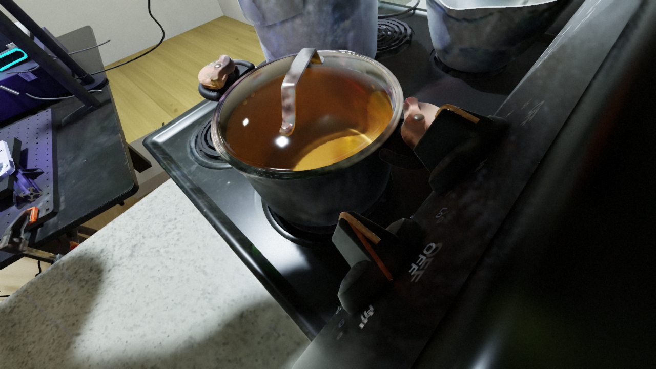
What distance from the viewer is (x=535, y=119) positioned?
0.287 ft

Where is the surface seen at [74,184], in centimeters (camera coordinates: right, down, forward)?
(-57.9, 0.1, 55.7)

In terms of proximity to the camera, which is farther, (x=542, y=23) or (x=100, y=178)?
(x=100, y=178)

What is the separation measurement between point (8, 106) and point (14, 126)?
71 mm

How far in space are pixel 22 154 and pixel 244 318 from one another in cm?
76.9

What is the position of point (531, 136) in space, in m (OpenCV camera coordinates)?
(0.066, -0.016, 0.079)

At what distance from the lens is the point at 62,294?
403 mm

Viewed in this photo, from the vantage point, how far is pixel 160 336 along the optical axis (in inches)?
13.68

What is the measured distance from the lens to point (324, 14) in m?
0.40

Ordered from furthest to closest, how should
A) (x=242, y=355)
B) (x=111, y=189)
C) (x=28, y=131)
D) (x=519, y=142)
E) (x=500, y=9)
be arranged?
(x=28, y=131) → (x=111, y=189) → (x=500, y=9) → (x=242, y=355) → (x=519, y=142)

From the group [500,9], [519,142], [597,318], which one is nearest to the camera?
[597,318]

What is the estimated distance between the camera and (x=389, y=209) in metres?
0.36

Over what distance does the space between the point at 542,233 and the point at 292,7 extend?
1.481 feet

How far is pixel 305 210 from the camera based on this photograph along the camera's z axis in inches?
11.64

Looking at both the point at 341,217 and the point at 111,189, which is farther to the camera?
the point at 111,189

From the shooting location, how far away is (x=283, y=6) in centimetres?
38.3

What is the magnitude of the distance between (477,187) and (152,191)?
23.17 inches

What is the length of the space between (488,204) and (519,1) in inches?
26.30

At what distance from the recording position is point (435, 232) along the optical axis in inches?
3.35

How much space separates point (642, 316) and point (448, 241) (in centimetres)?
3.6

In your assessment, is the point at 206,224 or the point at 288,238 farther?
the point at 206,224

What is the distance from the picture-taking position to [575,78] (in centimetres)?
8.6

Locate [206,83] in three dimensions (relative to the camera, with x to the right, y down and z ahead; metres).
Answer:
(-0.159, -0.132, 0.321)
